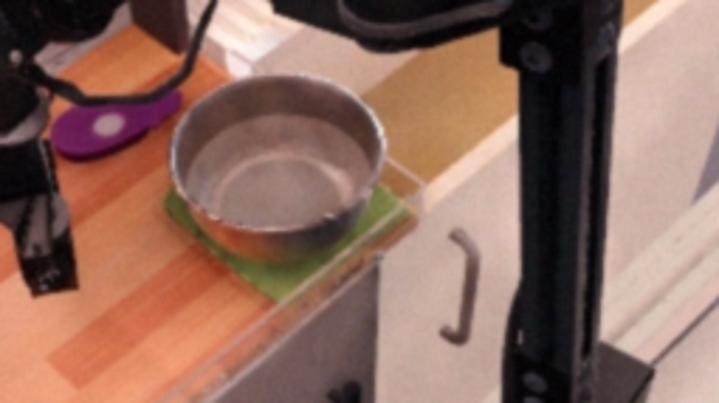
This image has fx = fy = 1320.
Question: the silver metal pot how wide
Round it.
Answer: 12 cm

